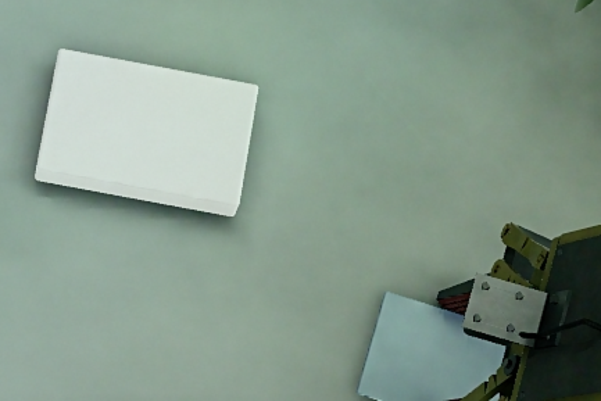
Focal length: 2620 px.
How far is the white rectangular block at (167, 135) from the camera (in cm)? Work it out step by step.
Real size ≈ 10.6 cm
Opposite edges: (46, 113), (248, 151)
Size in pixels = √((248 − 46)² + (151 − 113)²) = 206 px
Distance from the camera = focal length × real size ÷ size in pixels = 2620 × 10.6 ÷ 206 = 134.8 cm
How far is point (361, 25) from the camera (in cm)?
139.1
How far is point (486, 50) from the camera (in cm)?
139.0
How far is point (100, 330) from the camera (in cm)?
133.5
